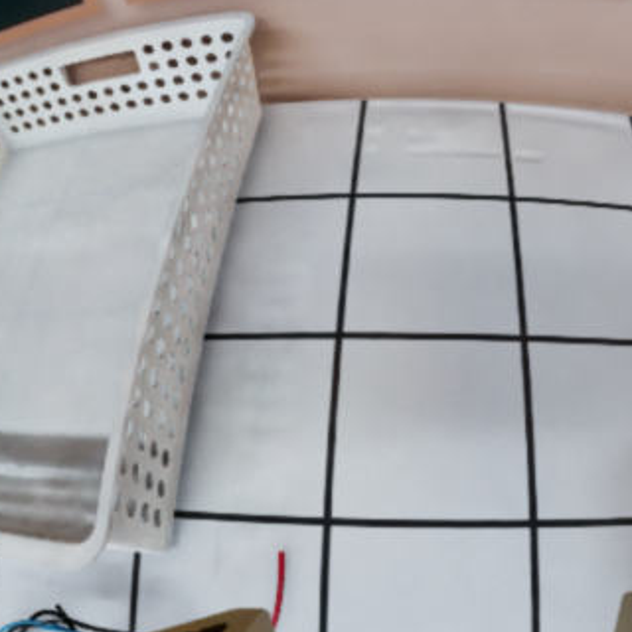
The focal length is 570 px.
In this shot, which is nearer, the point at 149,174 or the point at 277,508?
the point at 277,508

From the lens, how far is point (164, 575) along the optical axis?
0.854 ft

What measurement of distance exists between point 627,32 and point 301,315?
0.980ft

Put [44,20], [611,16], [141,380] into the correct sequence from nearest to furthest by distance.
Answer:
[141,380] < [611,16] < [44,20]

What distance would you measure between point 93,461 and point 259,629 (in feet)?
0.80

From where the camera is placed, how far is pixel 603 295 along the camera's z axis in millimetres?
297

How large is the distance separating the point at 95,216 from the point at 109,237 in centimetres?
2.8

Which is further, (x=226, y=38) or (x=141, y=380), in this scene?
(x=226, y=38)

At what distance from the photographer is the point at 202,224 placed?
30.8 centimetres

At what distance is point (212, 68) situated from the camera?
0.38 meters

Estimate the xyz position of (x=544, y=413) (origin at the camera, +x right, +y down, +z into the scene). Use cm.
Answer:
(11.5, 4.8, 26.8)

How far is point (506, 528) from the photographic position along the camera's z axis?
0.24 m

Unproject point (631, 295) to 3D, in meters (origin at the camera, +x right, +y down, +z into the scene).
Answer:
(0.179, -0.017, 0.294)

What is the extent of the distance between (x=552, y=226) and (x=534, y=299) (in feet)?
0.18

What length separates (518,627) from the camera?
219 mm

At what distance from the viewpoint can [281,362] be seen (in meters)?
0.31

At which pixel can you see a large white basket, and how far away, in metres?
(115, 249), 0.366 metres

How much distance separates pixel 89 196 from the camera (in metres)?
0.40
